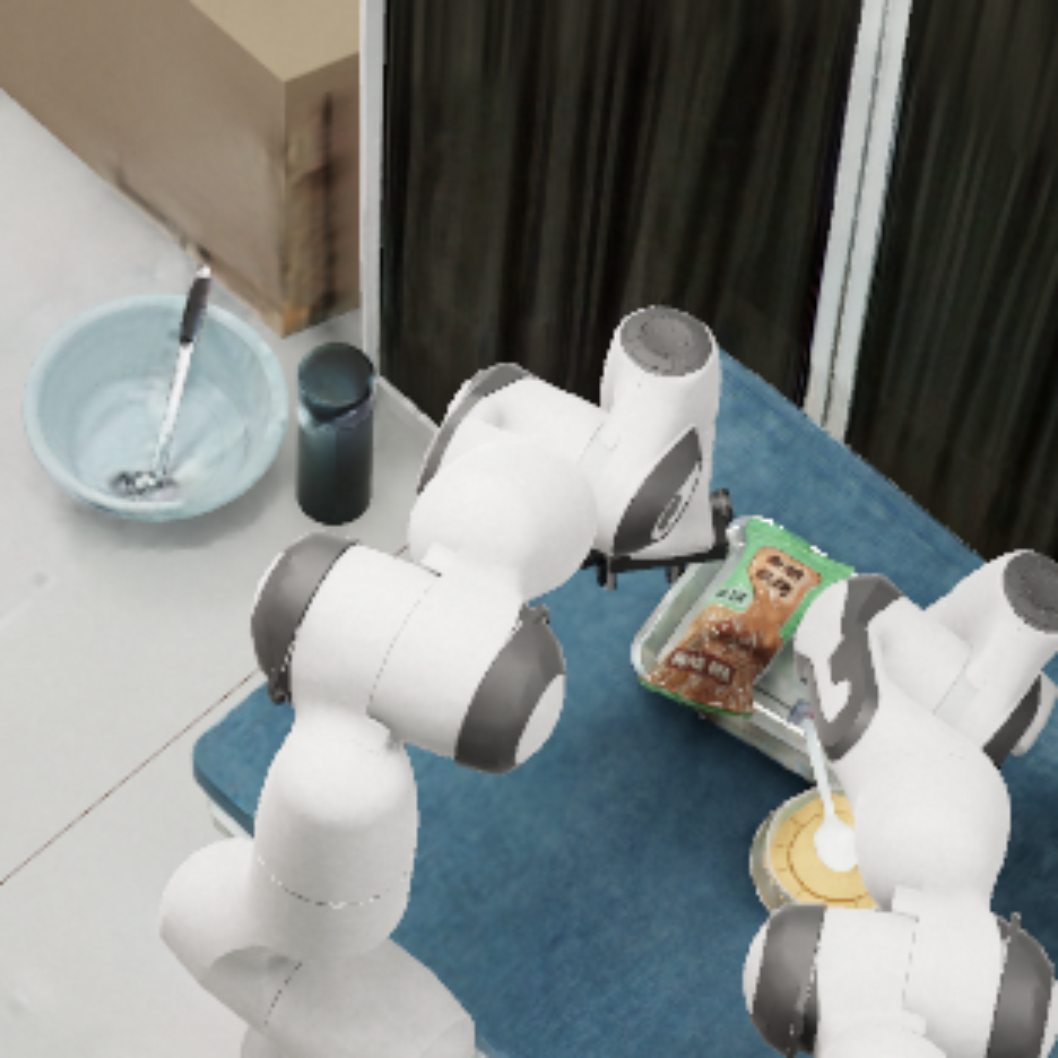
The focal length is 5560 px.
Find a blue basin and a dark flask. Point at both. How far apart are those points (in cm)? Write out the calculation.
Blue basin: at (228, 412), depth: about 544.4 cm
Dark flask: at (337, 483), depth: about 532.4 cm
Gap across the image: about 13.9 cm
Depth gap = 544.4 - 532.4 = 12.0 cm
Distance = sqrt(gap across the image^2 + depth gap^2) = sqrt(13.9^2 + 12.0^2) = 18.4 cm
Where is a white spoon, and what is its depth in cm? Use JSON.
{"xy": [835, 835], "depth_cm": 440.0}
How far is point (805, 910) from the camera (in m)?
3.85
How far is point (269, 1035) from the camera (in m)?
3.93
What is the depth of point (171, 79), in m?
5.29
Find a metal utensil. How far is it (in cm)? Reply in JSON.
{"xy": [154, 479], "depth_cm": 538.1}
